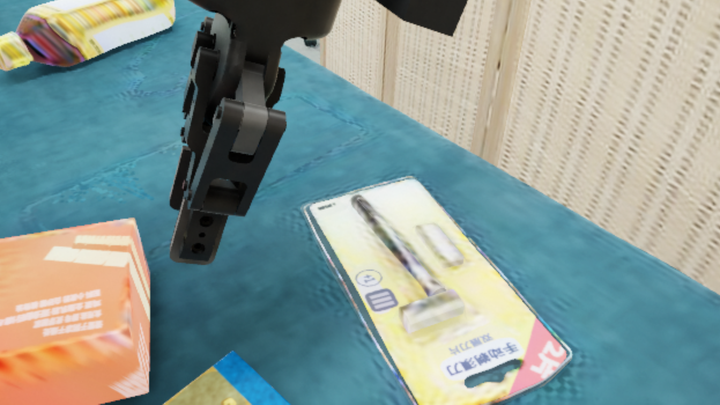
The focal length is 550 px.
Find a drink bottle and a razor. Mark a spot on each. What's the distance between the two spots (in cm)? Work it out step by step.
Drink bottle: pixel (132, 9), depth ~ 63.9 cm
Razor: pixel (430, 306), depth ~ 32.4 cm
Offset in the image plane ~ 40.2 cm
Depth offset = 63.9 - 32.4 = 31.5 cm
Distance = sqrt(offset in the image plane**2 + depth offset**2) = sqrt(40.2**2 + 31.5**2) = 51.1 cm
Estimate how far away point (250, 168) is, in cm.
22.2
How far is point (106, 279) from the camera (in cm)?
29.5
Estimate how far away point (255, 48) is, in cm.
22.4
